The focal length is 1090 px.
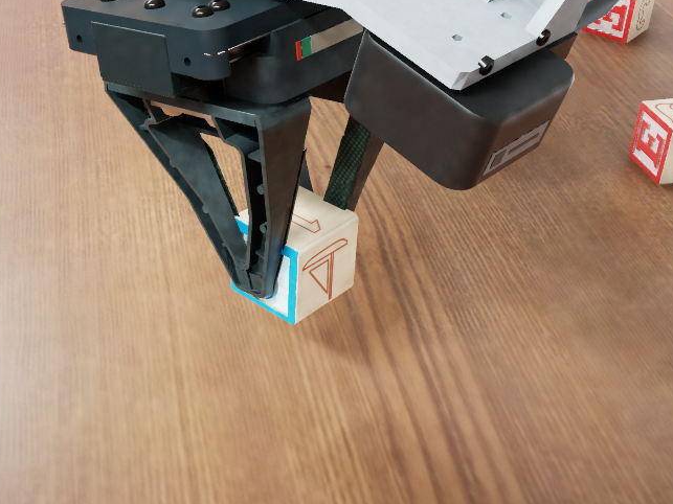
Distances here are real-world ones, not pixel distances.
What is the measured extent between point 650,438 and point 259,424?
132 mm

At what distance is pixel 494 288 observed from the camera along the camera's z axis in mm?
442

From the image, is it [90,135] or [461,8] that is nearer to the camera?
[461,8]

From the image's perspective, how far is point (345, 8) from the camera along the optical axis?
0.26 metres

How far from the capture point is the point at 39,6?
655 mm

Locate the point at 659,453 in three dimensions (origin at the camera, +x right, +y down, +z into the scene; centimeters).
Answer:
(10.7, 6.7, 37.1)

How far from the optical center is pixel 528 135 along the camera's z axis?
0.888ft

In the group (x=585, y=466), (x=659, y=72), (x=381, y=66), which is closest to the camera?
(x=381, y=66)

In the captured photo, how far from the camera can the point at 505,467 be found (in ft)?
1.18

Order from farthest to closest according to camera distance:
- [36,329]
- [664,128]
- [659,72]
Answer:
1. [659,72]
2. [664,128]
3. [36,329]

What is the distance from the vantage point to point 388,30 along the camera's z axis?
0.26 metres

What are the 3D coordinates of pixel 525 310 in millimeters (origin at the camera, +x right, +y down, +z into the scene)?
(74, 23, 431)

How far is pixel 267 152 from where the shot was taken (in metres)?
0.30

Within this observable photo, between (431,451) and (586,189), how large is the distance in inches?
7.59

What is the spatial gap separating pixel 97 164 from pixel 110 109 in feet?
0.18

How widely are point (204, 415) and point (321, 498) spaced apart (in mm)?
53

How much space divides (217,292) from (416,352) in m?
0.08

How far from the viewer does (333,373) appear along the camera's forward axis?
0.39m

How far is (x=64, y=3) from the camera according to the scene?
0.30 metres

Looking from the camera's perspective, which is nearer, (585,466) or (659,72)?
(585,466)

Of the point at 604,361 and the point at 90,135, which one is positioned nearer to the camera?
the point at 604,361

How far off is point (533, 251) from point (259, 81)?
210mm

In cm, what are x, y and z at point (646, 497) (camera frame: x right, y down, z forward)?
(9.8, 7.8, 35.4)
